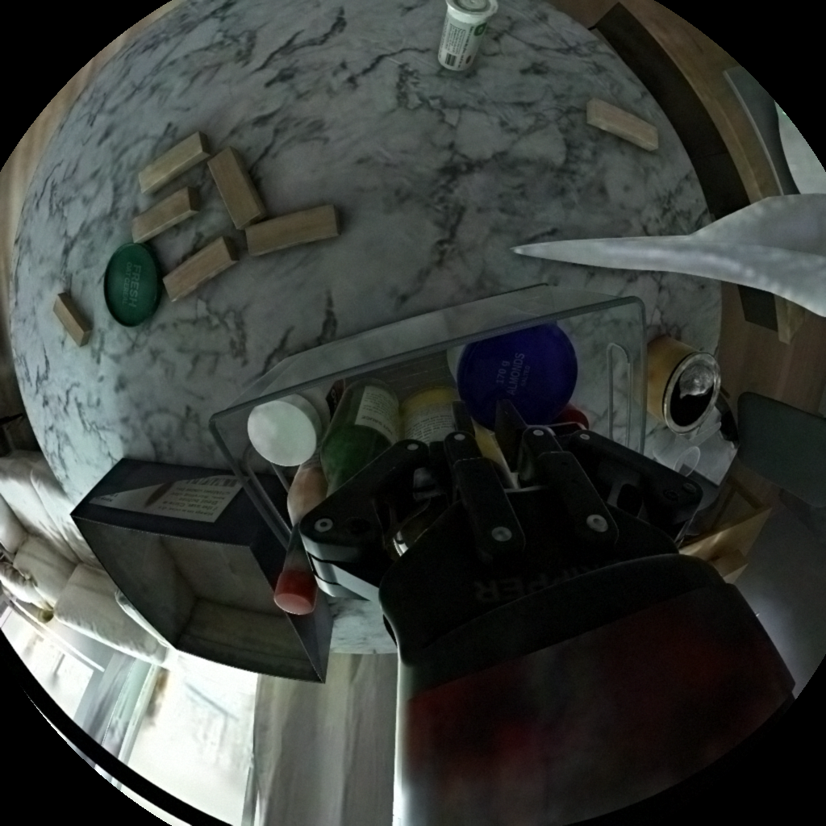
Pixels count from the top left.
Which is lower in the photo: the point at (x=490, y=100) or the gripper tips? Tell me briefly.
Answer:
In the photo, the gripper tips appear lower than the point at (x=490, y=100).
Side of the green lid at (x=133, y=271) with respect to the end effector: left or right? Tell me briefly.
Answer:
Left, I think.
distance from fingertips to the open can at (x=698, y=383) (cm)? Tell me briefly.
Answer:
Around 25.8 cm, I'd say.
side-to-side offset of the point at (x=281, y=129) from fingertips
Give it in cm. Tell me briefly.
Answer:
14.5 cm to the left.
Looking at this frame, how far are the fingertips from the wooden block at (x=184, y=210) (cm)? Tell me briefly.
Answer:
29.1 cm away.
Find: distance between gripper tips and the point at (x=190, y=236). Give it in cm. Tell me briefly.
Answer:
About 29.0 cm from the point at (x=190, y=236).
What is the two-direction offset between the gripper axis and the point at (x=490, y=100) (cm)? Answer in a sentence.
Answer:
Shift 3.1 cm to the right and 23.6 cm up.
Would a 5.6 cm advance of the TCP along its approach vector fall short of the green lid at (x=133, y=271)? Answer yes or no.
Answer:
yes
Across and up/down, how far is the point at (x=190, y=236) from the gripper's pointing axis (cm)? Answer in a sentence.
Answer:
Aligning the claw with the point at (x=190, y=236) in gripper coordinates takes 23.6 cm to the left and 12.6 cm up.
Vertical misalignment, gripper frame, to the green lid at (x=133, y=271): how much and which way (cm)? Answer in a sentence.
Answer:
Go 10.8 cm up.
